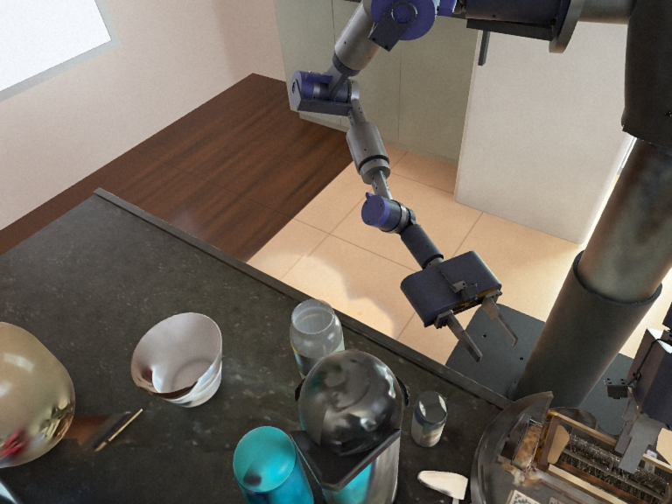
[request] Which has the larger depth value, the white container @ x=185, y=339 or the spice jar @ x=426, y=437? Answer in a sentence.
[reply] Measured from the camera, the farther of the white container @ x=185, y=339 and the spice jar @ x=426, y=437 is the white container.
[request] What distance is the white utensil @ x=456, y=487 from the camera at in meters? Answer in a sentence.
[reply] The white utensil @ x=456, y=487 lies at roughly 0.70 meters from the camera.
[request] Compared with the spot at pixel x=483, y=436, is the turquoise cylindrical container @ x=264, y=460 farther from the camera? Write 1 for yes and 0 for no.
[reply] 0
